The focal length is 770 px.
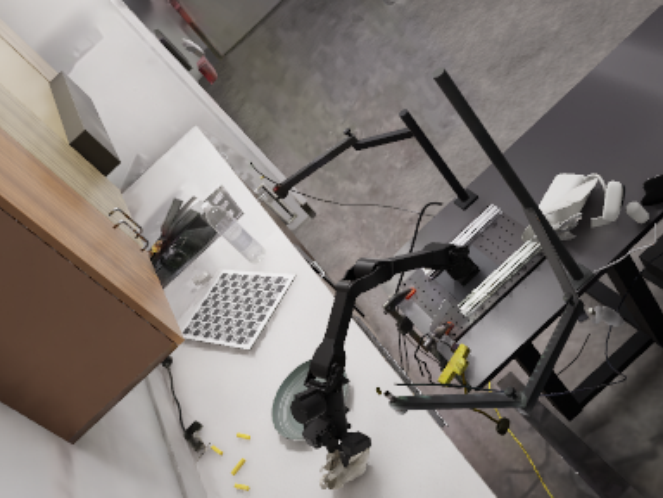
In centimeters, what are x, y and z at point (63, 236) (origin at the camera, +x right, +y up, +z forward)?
(-55.2, 2.7, 156.4)

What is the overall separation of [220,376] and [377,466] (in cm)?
74.2

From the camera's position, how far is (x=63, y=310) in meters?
1.584

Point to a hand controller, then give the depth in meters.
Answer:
[615,203], 1.821 meters

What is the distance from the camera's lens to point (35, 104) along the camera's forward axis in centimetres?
240.5

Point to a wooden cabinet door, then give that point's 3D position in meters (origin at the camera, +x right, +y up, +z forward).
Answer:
[47,203], at (-0.618, 0.100, 1.656)

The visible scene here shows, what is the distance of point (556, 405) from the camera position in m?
2.432

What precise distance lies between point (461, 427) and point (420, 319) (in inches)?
35.44

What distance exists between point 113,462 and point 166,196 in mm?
1785

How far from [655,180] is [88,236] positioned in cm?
136.2

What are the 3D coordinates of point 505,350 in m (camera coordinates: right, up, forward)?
(0.423, -0.246, 1.873)

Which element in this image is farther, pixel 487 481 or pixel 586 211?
pixel 487 481

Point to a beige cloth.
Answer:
(335, 481)

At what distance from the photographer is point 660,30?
226.3cm

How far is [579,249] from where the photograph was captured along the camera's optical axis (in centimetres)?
193.2

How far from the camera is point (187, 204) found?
9.761 feet

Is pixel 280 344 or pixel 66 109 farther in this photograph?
pixel 66 109

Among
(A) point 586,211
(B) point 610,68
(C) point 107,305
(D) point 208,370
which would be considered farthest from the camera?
(D) point 208,370

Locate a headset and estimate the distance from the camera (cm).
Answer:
[572, 192], 194.8 cm

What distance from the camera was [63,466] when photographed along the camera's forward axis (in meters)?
1.632

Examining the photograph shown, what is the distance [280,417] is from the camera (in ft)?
6.939

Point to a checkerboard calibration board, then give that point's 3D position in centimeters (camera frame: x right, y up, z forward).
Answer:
[251, 306], at (-26.4, -19.0, 251.4)
